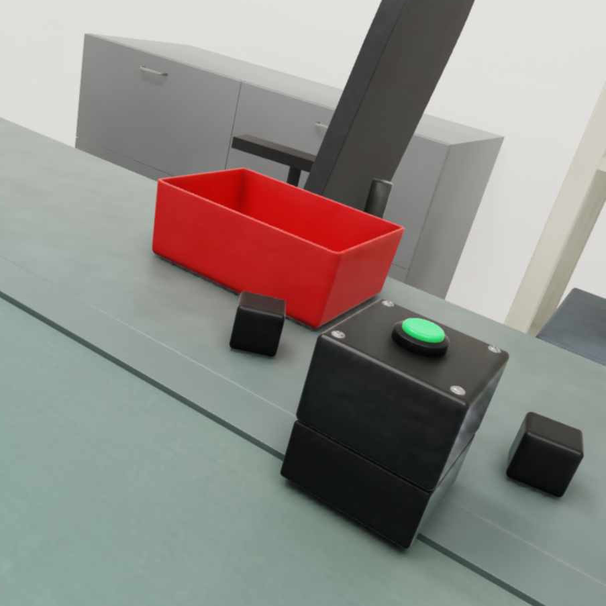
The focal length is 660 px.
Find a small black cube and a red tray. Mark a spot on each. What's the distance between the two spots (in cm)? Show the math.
Small black cube: pixel (534, 458), depth ≈ 34.1 cm
Red tray: pixel (236, 209), depth ≈ 60.1 cm
Gap across the image ≈ 24.1 cm
Depth gap = 60.1 − 34.1 = 26.0 cm
Total distance = √(gap across the image² + depth gap²) = √(24.1² + 26.0²) = 35.5 cm
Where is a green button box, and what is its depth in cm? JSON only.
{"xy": [400, 374], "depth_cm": 26.4}
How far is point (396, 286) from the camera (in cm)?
58.1
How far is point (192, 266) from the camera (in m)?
0.503
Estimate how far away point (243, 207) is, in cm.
59.9
